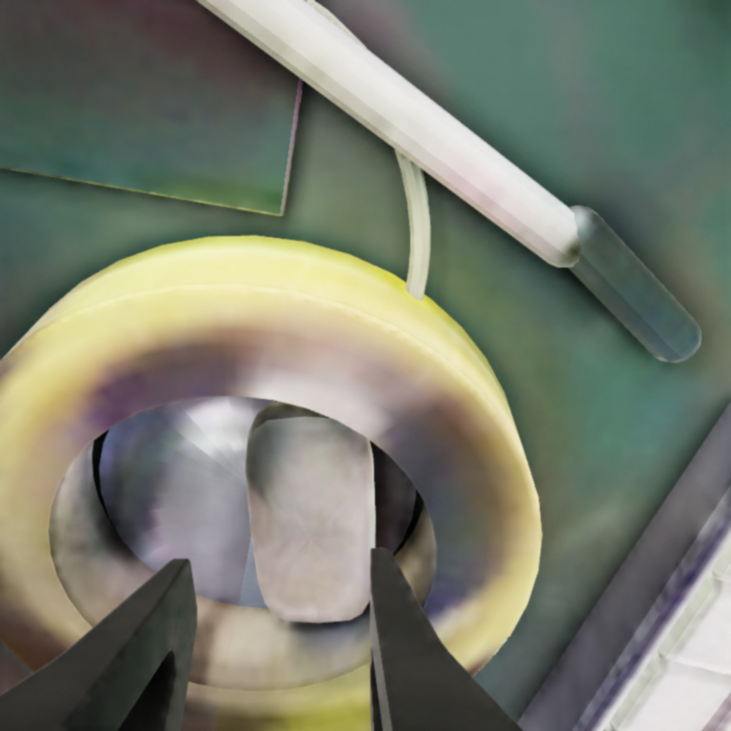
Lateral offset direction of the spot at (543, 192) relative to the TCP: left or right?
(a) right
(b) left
(a) right
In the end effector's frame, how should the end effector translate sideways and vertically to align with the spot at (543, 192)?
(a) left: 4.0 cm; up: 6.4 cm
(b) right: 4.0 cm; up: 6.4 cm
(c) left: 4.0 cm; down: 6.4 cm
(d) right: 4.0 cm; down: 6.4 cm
(b) right: 4.0 cm; up: 6.4 cm
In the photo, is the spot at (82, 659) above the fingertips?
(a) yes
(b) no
(b) no
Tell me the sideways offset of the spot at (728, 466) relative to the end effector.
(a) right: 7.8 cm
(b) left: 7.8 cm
(a) right: 7.8 cm
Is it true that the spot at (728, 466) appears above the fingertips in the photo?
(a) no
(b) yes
(b) yes
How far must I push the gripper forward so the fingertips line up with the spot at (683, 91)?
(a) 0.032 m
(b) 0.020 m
(b) 0.020 m
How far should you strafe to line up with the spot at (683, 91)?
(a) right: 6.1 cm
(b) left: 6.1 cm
(a) right: 6.1 cm
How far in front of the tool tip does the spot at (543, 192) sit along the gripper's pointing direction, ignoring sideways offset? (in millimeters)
13 mm
